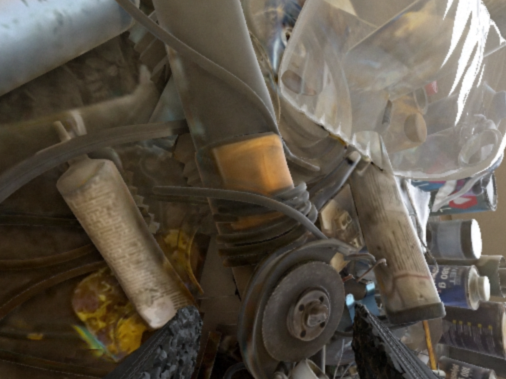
Input: How much approach distance remains between the fingertips and the grey flexible strip @ [8, 180] (cm)? Use a full sentence.
Output: Along where the gripper points, the separation between its tips and the grey flexible strip @ [8, 180] is 6.1cm.
Input: Please report the up or down distance, in the wrist camera image, between the gripper's pointing line and the large clear water jug @ [420, 65]. Answer in cm. Use a full sentence.
Output: In the eye-in-hand camera, the up/down gap between the gripper's aim and the large clear water jug @ [420, 65] is 8.8cm up.
Input: How much do the fingers need to go left or right to get in line with the grey flexible strip @ [8, 180] (cm)? Use a full sentence.
Output: The left-right offset of the grey flexible strip @ [8, 180] with respect to the end effector is 14.5cm to the left.
